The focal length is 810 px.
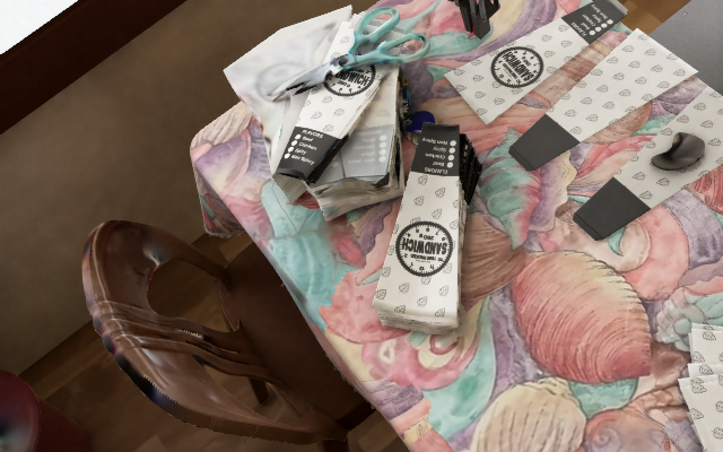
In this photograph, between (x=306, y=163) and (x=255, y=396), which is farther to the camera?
(x=255, y=396)

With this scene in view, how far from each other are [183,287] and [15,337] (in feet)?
1.373

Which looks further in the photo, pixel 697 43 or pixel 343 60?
pixel 697 43

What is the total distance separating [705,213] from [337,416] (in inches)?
25.10

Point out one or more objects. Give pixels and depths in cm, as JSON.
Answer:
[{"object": "white paper pack", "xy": [634, 202], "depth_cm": 111.3}, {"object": "dark curved slab", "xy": [684, 155], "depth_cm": 112.5}]

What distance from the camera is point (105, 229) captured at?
1204 millimetres

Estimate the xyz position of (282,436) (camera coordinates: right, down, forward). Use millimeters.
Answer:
(-106, 285, 1093)

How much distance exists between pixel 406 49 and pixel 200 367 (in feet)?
1.988

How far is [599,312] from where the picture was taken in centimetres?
105.4

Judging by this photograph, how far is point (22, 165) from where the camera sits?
164.0 cm

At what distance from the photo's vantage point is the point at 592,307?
1059 mm

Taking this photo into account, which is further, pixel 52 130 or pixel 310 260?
pixel 52 130

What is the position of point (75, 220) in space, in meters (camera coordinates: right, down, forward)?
(-0.650, -0.012, 1.836)

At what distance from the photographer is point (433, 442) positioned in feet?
3.373

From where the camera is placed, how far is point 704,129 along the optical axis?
1146 millimetres

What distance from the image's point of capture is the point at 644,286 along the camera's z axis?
1.057 m

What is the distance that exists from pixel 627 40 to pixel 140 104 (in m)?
1.002

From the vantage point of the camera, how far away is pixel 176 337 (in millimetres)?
1169
